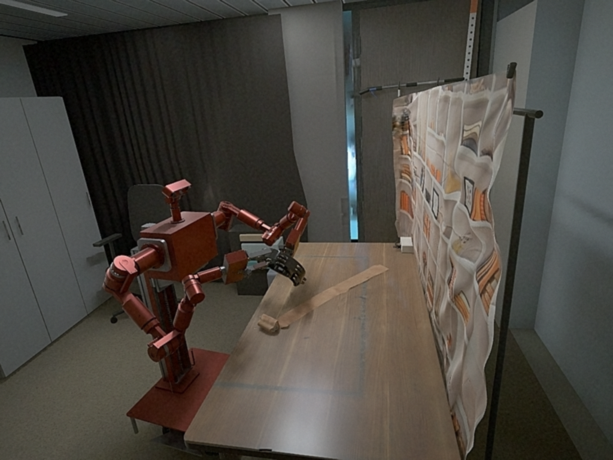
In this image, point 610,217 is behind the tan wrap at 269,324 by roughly 0.36 meters.
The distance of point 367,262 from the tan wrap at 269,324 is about 0.77 meters.
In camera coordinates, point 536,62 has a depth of 2.19 meters.
